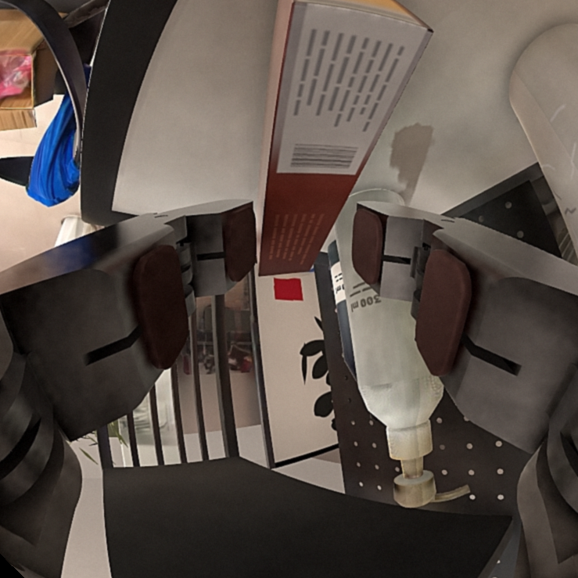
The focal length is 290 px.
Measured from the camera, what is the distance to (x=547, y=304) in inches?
1.41

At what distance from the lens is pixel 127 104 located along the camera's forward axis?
10.1 cm

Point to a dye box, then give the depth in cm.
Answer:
(326, 106), 7.7 cm

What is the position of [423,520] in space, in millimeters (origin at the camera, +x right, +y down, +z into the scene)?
(127, 236, 207)

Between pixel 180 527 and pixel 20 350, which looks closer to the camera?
pixel 20 350

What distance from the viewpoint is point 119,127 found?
0.11m

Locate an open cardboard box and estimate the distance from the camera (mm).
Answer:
(39, 96), 356 mm

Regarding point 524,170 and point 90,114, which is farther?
point 524,170

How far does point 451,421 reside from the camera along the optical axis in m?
0.23

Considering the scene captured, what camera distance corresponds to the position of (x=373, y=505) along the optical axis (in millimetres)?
271

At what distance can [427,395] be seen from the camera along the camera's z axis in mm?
149

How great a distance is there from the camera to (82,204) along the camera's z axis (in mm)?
165

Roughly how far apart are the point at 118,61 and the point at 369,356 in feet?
0.65

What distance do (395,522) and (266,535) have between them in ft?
0.43

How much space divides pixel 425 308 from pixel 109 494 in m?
0.48

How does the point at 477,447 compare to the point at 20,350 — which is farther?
the point at 477,447

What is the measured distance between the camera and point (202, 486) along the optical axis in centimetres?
38.4

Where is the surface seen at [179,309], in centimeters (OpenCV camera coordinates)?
(-3.0, 0.6, 7.7)

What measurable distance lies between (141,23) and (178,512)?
1.461 feet
